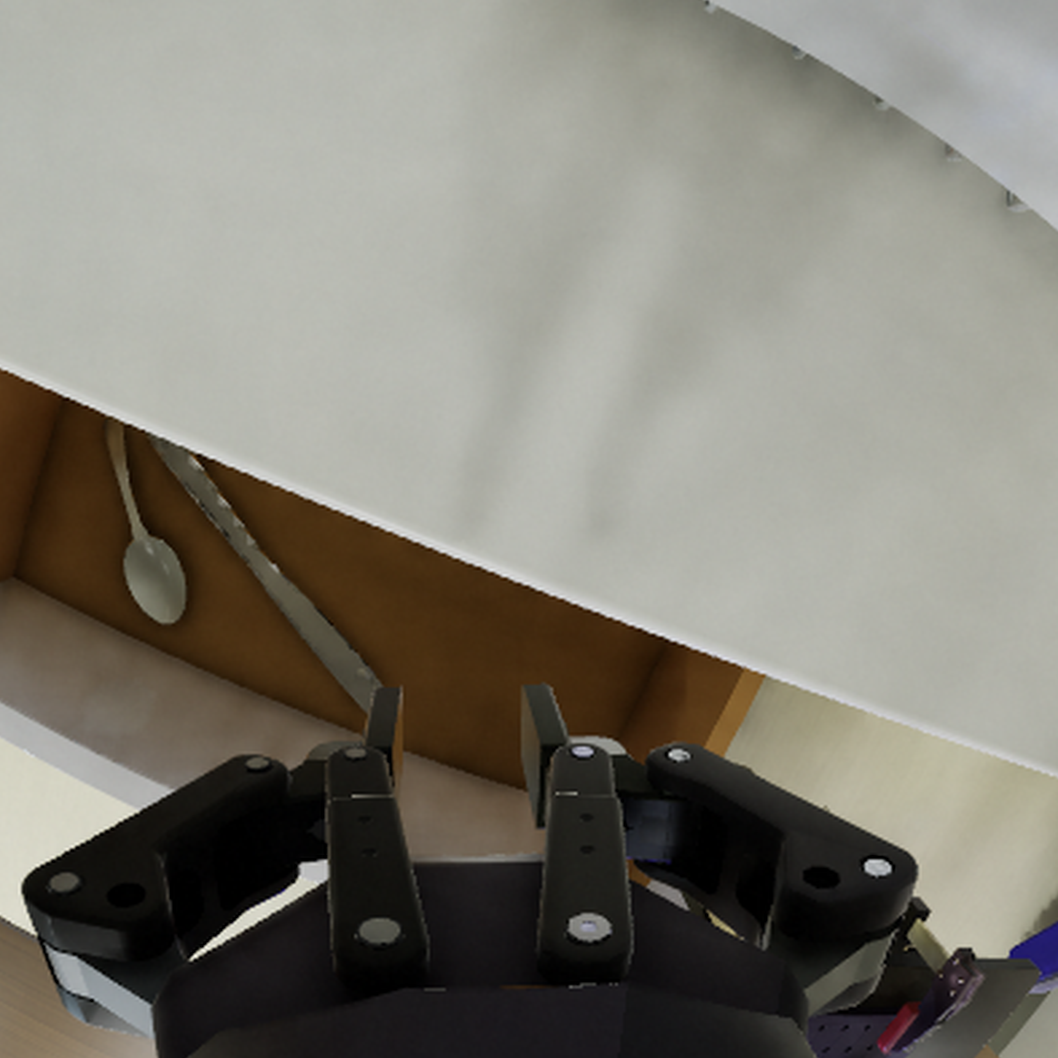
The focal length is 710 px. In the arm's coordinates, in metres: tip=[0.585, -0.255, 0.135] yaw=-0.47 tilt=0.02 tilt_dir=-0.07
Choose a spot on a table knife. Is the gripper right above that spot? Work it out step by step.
Table knife: pixel (304, 624)
Going straight down, the gripper lands at: (448, 566)
Gap right in the image ≈ -0.076 m
Gap up in the image ≈ -0.031 m
Image right, in the arm's axes = (cos(yaw), sin(yaw)) = (cos(-0.47), sin(-0.47)) = (0.892, -0.453)
Image up, in the arm's axes = (-sin(yaw), cos(yaw)) = (0.453, 0.892)
Move = gap right · image right + gap up · image up = -0.076 · (0.892, -0.453) + (-0.031) · (0.453, 0.892) = (-0.082, 0.007) m
Target = tip + move = (0.585, -0.255) + (-0.082, 0.007) = (0.503, -0.248) m
Distance to move = √((-0.082)² + 0.007²) = 0.082 m
Lined up (within 0.02 m)? 0.082 ≥ 0.02, so no
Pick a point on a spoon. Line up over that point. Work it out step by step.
Spoon: pixel (165, 605)
Going straight down, the gripper lands at: (448, 566)
Gap right in the image ≈ -0.155 m
Gap up in the image ≈ -0.022 m
Image right, in the arm's axes = (cos(yaw), sin(yaw)) = (cos(-0.47), sin(-0.47)) = (0.892, -0.453)
Image up, in the arm's axes = (-sin(yaw), cos(yaw)) = (0.453, 0.892)
Move = gap right · image right + gap up · image up = -0.155 · (0.892, -0.453) + (-0.022) · (0.453, 0.892) = (-0.148, 0.051) m
Target = tip + move = (0.585, -0.255) + (-0.148, 0.051) = (0.437, -0.204) m
Distance to move = √((-0.148)² + 0.051²) = 0.157 m
Already lined up (within 0.02 m)? 0.157 ≥ 0.02, so no
